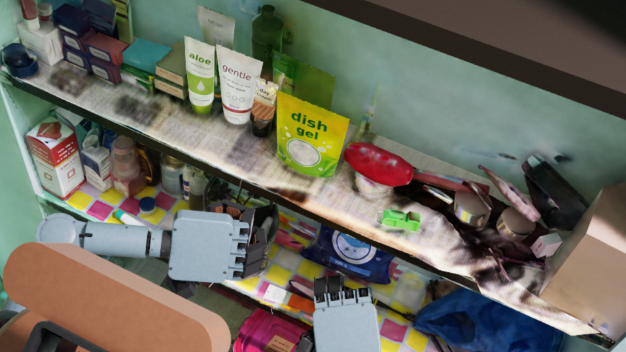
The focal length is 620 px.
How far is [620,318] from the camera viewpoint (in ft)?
2.65

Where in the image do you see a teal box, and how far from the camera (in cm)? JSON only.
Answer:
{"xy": [153, 52], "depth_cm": 103.6}

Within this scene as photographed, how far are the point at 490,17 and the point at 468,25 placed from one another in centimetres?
3.2

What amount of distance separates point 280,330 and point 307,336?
0.32m

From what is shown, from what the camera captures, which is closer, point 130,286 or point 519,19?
point 130,286

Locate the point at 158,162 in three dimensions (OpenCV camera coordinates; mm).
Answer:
(-316, -27, 1269)

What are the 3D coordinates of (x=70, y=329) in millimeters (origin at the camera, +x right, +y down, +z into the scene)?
(-157, 99, 402)

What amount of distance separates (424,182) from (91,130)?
2.266 ft

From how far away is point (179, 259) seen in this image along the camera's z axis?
93.4 centimetres

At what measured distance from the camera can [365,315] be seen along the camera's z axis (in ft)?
3.39

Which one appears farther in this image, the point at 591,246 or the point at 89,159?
the point at 89,159

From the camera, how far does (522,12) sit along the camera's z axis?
0.67 m

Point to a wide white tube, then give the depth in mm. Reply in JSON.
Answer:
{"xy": [244, 79], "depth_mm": 960}

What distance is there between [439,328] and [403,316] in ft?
0.25

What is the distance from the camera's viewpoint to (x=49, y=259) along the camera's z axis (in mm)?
410

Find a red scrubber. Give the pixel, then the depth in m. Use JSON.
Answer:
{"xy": [374, 162], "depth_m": 0.921}

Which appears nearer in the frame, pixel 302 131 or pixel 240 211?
pixel 302 131

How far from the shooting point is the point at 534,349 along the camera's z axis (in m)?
1.05

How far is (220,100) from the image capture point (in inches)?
41.40

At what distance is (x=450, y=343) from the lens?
1.12 metres
